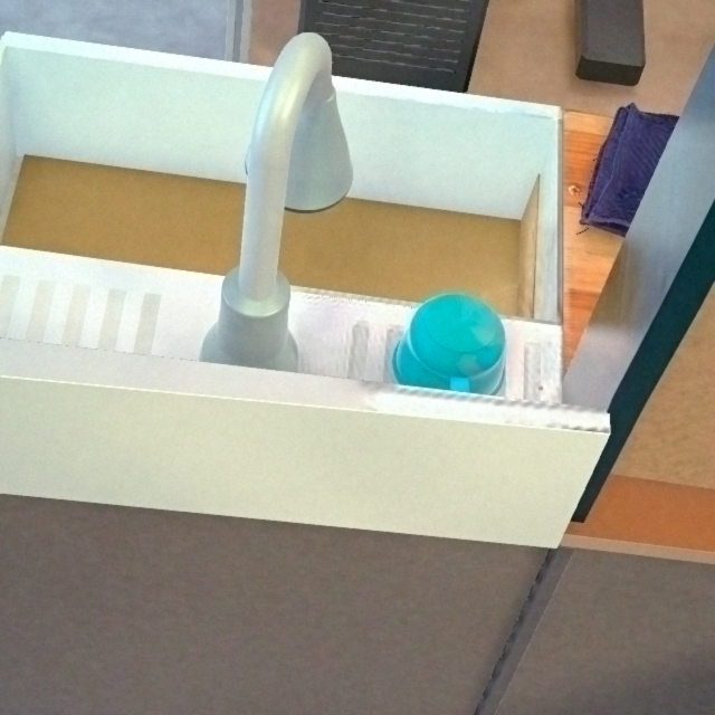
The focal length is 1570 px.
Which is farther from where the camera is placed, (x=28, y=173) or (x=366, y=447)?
(x=28, y=173)

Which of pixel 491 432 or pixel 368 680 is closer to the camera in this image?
pixel 491 432

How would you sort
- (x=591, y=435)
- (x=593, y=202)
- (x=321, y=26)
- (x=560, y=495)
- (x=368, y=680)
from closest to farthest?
(x=591, y=435) → (x=560, y=495) → (x=593, y=202) → (x=368, y=680) → (x=321, y=26)

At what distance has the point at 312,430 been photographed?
27.62 inches

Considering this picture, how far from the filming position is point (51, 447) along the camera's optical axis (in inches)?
28.54

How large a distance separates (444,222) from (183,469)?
329 mm

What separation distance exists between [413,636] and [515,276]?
0.777 ft

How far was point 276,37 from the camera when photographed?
4.762 ft

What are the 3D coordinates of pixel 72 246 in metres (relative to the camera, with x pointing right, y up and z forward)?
(-0.174, 0.068, 0.957)

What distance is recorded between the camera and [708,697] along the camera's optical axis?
934mm

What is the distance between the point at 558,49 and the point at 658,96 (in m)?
0.105

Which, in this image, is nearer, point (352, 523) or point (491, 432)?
point (491, 432)

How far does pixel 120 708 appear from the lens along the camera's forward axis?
101.8cm

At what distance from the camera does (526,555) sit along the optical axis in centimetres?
80.7

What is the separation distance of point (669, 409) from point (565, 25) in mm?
837

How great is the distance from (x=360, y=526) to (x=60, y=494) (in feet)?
0.481

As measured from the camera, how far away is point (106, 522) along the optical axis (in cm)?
81.2

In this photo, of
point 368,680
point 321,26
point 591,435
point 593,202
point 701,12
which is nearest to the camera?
point 591,435

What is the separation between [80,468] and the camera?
2.426 ft

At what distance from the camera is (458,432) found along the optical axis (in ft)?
2.287

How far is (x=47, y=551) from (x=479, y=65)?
776 millimetres

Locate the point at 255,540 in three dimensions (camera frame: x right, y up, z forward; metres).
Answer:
(-0.053, -0.095, 0.815)

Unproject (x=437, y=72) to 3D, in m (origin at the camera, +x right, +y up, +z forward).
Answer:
(0.072, 0.256, 1.405)
